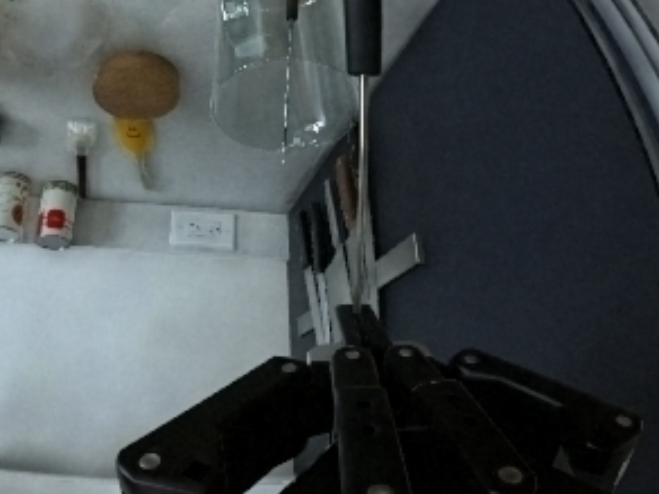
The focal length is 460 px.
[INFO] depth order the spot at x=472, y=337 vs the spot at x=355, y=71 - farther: the spot at x=472, y=337
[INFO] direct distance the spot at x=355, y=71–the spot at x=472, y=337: 32.1 cm
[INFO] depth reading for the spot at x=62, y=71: 49.7 cm
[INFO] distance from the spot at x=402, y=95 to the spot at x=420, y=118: 5.8 cm
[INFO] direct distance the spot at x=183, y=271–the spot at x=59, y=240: 25.0 cm
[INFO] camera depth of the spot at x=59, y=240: 72.4 cm
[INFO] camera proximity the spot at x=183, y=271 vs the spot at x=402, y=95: the spot at x=402, y=95
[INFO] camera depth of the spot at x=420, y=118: 50.8 cm
